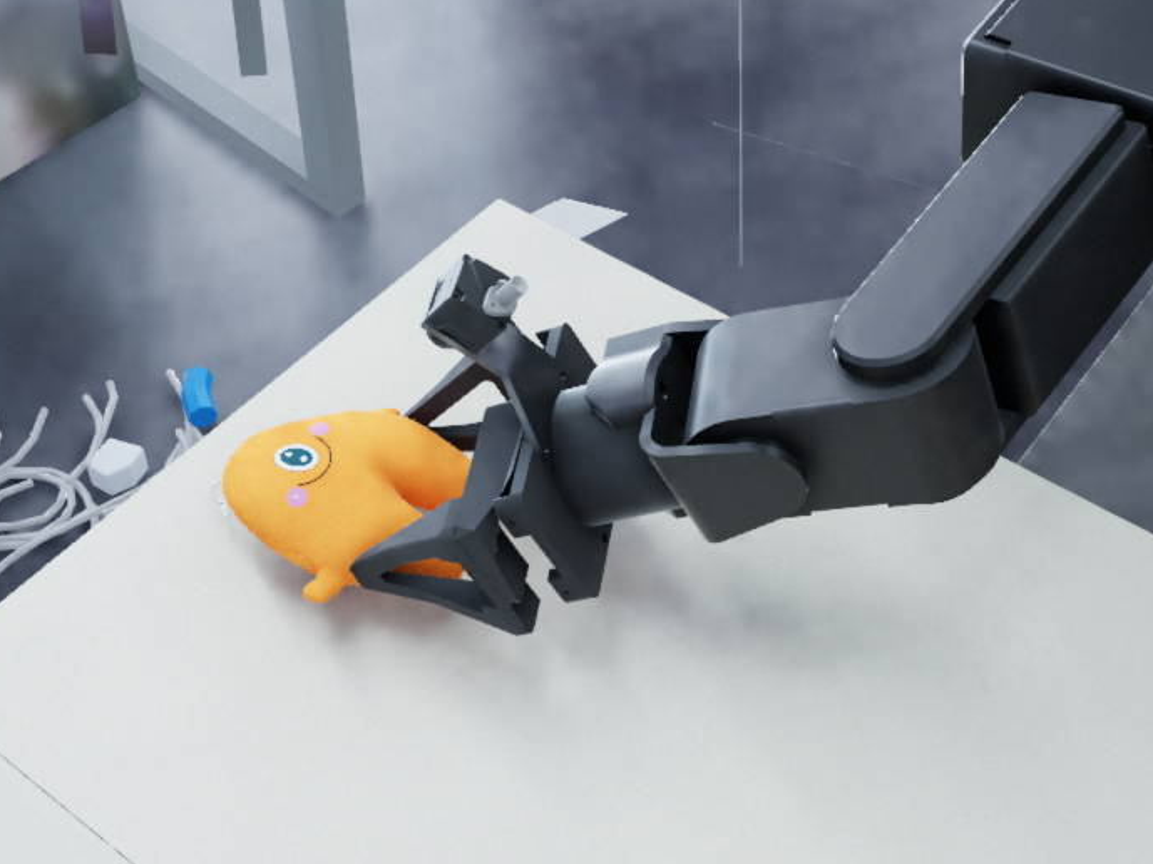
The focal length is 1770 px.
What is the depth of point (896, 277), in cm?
64.6
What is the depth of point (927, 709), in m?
0.742
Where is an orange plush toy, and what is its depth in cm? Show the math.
Location: (342, 498)
Opposite edges: (264, 544), (409, 419)
Size in the image = √((409 - 264)² + (544 - 419)²) = 191 px
Real size ≈ 8.4 cm
Depth = focal length · real size / size in the image = 1770 · 8.4 / 191 = 77.8 cm
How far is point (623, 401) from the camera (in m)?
0.678
